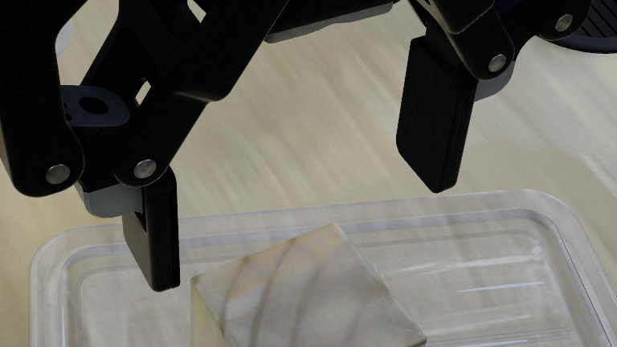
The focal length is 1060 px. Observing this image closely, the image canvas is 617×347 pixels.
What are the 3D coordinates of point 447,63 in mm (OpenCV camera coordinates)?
(34, -27, 258)

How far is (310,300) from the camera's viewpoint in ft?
0.987

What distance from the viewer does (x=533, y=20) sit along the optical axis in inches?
9.90

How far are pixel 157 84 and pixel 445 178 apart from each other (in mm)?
95

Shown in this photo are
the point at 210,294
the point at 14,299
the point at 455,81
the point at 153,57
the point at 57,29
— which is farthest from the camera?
the point at 14,299

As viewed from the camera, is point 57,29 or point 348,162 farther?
point 348,162

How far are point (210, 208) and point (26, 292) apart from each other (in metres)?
0.087

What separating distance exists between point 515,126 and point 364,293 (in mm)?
239

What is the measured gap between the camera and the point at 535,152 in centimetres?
50.8

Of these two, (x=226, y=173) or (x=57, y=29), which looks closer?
(x=57, y=29)

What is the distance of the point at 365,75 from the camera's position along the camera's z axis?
539 mm

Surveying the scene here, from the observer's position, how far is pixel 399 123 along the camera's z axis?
0.936ft

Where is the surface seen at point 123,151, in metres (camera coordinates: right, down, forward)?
(-0.037, -0.004, 0.212)

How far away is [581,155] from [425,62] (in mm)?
266

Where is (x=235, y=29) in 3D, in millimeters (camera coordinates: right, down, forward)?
(-14, -27, 198)

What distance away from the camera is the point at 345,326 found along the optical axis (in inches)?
11.63

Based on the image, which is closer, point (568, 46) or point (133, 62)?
point (133, 62)

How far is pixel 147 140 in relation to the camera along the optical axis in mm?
212

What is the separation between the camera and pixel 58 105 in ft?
0.636

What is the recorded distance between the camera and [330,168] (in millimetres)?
490

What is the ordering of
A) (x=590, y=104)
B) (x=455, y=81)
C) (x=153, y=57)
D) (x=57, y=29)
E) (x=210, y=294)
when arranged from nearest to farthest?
(x=57, y=29) < (x=153, y=57) < (x=455, y=81) < (x=210, y=294) < (x=590, y=104)

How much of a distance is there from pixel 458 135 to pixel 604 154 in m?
0.268

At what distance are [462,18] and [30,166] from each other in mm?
95
